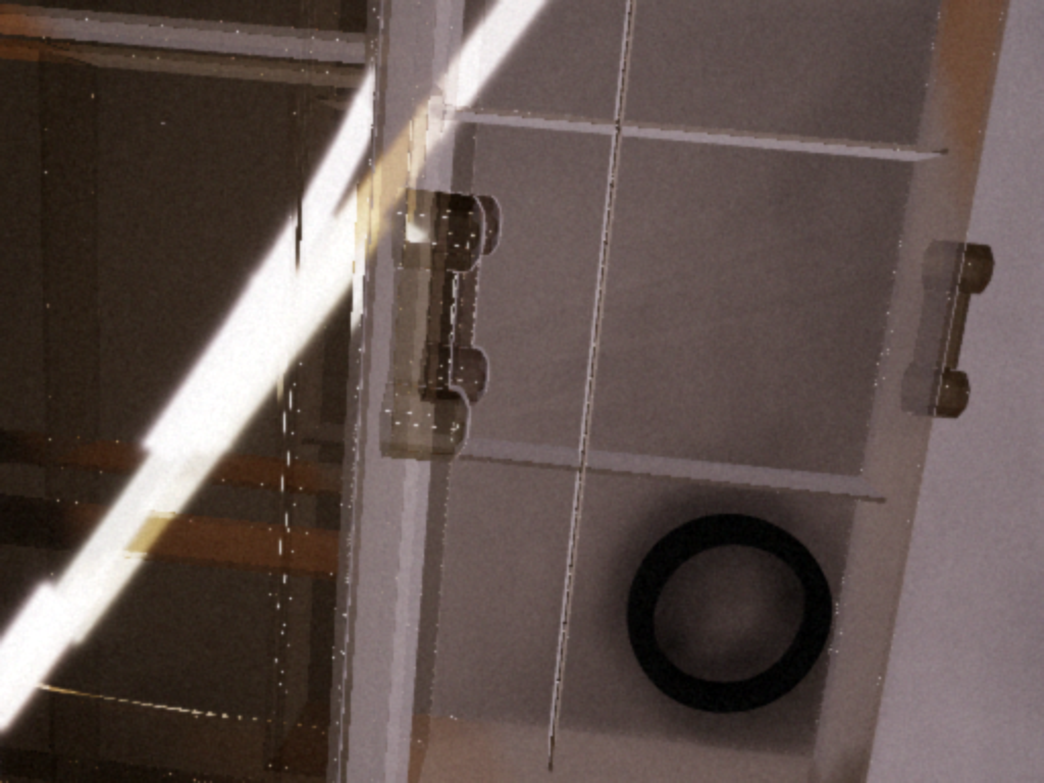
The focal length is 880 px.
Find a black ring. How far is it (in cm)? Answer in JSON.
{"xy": [798, 653], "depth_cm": 20.0}
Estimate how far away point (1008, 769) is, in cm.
21.6
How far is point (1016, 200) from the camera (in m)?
0.191
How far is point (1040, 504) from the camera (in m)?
0.203
